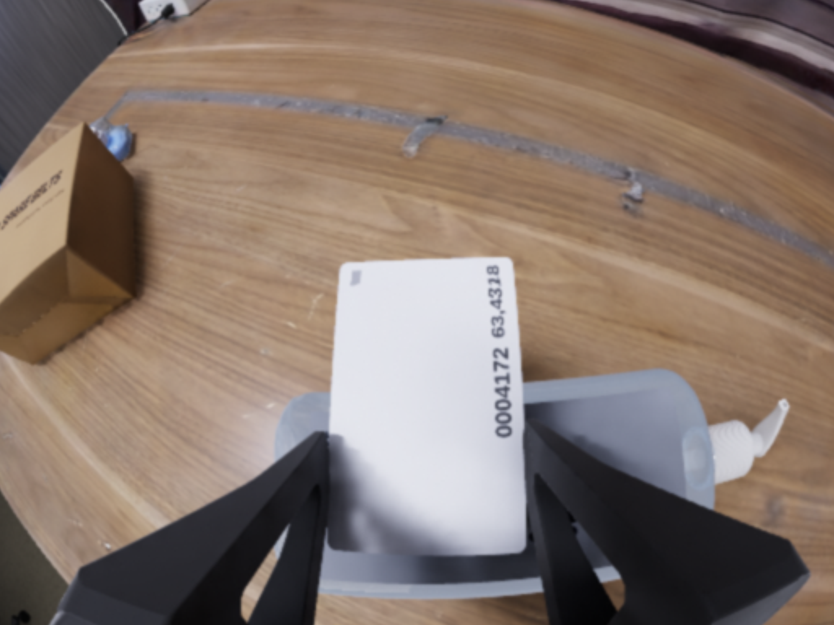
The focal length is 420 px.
- the white card seen at (425, 461) distance from lens (metres): 0.106
- width (the white card seen at (425, 461)) (metres): 0.054
- the cardboard box seen at (56, 249)–the white card seen at (425, 461) distance (metres): 0.273
